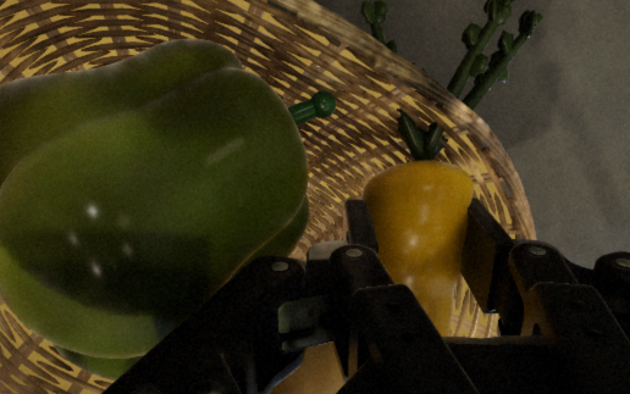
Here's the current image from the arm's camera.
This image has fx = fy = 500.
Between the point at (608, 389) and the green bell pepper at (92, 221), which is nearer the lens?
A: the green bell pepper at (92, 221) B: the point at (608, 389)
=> B: the point at (608, 389)
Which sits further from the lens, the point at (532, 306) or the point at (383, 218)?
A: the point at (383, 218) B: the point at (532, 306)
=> A: the point at (383, 218)
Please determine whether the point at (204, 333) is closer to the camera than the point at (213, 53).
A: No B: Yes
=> B: Yes
